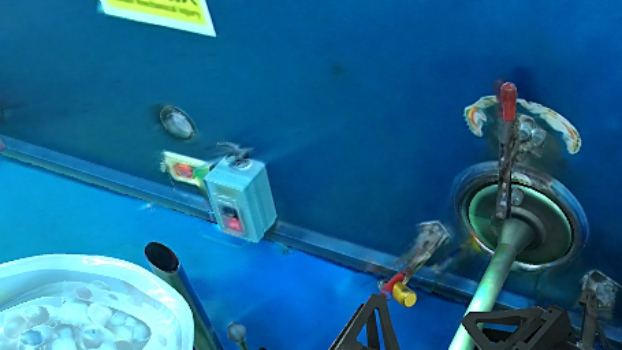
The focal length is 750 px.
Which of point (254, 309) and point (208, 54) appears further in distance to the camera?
point (254, 309)

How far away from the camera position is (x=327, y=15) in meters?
0.731

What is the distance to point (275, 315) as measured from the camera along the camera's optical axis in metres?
1.163

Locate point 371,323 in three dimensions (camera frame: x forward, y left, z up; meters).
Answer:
(0.790, -0.064, -0.156)

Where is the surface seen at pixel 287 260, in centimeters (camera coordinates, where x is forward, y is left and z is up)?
(103.6, 2.8, -11.5)

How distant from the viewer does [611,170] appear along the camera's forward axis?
66.8 cm

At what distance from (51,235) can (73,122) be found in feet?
1.076

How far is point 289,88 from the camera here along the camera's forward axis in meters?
0.832

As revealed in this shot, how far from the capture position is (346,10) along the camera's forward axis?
0.714 meters

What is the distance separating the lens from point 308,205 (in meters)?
0.965

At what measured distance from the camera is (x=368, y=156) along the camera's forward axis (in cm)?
83.9

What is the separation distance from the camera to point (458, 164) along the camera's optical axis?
0.772 meters

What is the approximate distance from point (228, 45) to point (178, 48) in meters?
0.077

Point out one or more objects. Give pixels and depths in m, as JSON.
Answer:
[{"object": "metal pipe", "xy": [536, 215], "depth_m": 0.735}, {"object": "light blue switch box", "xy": [250, 205], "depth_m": 0.944}]

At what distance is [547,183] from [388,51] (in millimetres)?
201

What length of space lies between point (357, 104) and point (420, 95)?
82 millimetres
